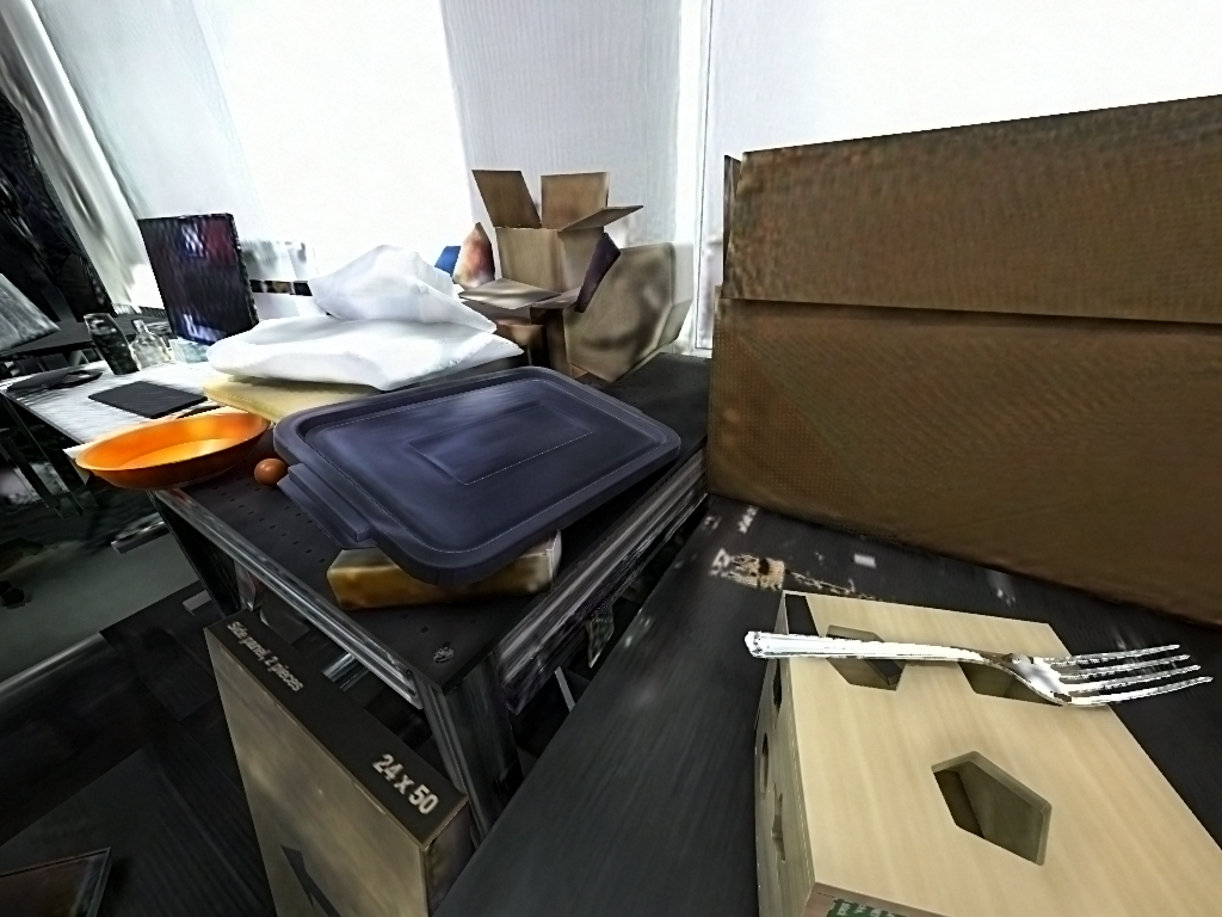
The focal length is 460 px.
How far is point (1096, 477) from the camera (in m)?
0.41
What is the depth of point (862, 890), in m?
0.15
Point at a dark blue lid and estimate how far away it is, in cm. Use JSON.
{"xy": [556, 436], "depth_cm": 51.4}
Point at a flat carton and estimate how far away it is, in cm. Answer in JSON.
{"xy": [393, 848], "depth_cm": 38.3}
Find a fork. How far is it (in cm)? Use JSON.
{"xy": [789, 644], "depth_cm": 24.2}
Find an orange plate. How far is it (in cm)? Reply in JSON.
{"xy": [121, 463], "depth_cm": 56.6}
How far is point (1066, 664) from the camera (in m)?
0.22
